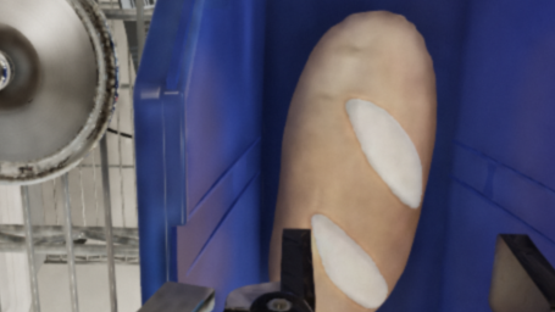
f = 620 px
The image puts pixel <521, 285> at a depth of 143 millimeters.
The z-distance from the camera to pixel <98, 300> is 1101 millimeters.
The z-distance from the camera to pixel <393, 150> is 232 millimeters.
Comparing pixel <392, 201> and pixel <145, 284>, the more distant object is pixel <392, 201>.
